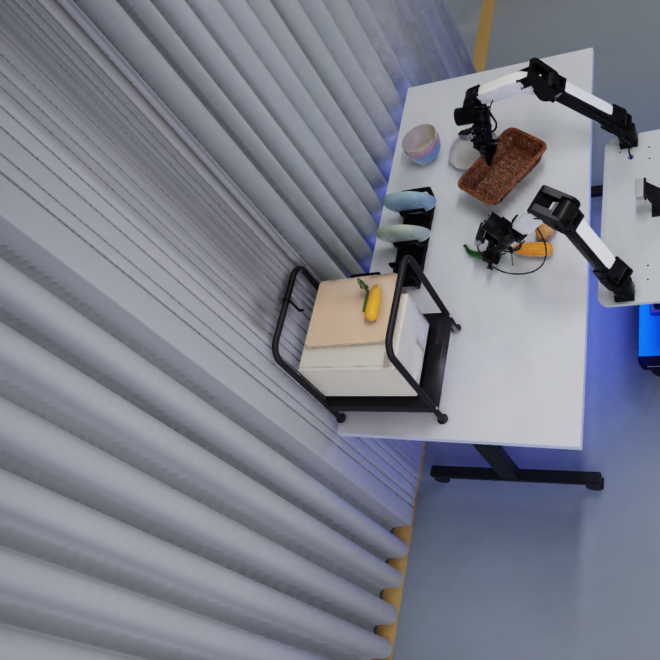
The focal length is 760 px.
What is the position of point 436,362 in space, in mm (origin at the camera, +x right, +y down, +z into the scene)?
(329, 100, 2336)

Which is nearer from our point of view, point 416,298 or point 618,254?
point 618,254

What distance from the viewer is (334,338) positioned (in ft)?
7.429

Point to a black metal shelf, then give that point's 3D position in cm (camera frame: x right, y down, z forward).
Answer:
(433,359), at (32.1, 9.1, 234.8)

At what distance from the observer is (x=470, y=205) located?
2.726 meters

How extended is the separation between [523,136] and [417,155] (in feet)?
1.360

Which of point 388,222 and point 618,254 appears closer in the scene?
point 618,254

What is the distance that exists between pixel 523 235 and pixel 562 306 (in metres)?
0.256

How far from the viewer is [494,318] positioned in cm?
244.2

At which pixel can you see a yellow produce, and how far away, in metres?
(376, 301), 2.218 metres

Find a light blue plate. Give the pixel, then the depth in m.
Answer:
(391, 204), 2.710 m

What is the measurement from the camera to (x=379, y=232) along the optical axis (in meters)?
2.633

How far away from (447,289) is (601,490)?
94.1 cm

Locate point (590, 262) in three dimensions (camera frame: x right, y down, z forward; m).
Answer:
(0.749, -0.196, 2.181)

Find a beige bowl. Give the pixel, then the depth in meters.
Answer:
(414, 146), 2.951 meters

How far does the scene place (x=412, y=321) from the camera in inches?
89.01

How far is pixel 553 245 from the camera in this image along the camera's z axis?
2.472m

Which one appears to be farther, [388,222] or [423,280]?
[388,222]

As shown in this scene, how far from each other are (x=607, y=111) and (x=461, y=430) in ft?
3.703

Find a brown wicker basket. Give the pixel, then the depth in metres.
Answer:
[505, 146], 2.663 metres

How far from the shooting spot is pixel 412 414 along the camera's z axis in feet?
7.904

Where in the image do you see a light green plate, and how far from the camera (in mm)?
(421, 234), 2617 mm

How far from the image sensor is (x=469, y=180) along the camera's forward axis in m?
2.659
